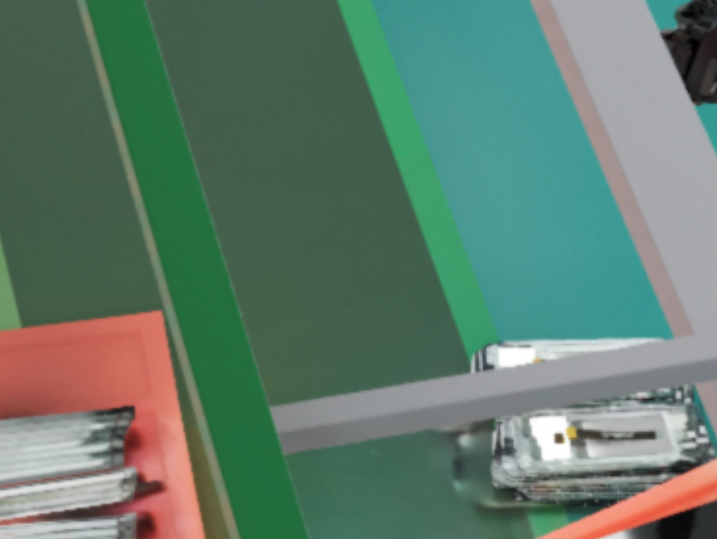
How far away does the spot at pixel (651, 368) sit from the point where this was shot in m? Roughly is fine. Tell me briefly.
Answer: It's roughly 1.9 metres from the lens.
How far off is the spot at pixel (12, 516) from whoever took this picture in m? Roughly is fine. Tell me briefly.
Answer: About 3.2 metres.
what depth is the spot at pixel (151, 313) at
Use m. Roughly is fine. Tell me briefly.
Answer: I'd say 3.5 metres.
